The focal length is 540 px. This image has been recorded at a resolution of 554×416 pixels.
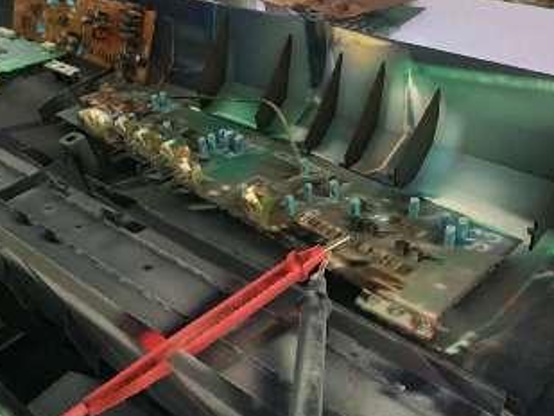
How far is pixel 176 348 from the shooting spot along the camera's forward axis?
0.191 m

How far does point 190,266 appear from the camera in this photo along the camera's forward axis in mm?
235

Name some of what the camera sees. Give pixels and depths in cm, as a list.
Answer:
- brown board [101,40]: 52.3 cm
- circuit board [217,155]: 37.6 cm

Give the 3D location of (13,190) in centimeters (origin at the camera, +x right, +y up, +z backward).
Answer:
(-14.1, 0.9, -30.7)

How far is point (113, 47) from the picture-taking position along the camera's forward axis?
0.513 meters

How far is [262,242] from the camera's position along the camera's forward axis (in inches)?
11.96

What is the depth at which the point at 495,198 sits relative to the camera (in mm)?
324

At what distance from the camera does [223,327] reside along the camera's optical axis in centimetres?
20.0

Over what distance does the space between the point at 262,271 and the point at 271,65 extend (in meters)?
0.212

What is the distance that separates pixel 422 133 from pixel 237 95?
0.585 ft

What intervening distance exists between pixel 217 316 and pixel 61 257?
0.093m

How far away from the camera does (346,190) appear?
325 millimetres

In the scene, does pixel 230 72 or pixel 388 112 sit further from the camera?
pixel 230 72

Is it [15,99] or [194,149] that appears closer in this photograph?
[194,149]

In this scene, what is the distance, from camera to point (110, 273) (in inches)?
9.45

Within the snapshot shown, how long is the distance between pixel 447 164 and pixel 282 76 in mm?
147

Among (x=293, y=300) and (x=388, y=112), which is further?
(x=388, y=112)

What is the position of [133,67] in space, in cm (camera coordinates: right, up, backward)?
(-12.8, 12.7, -49.8)
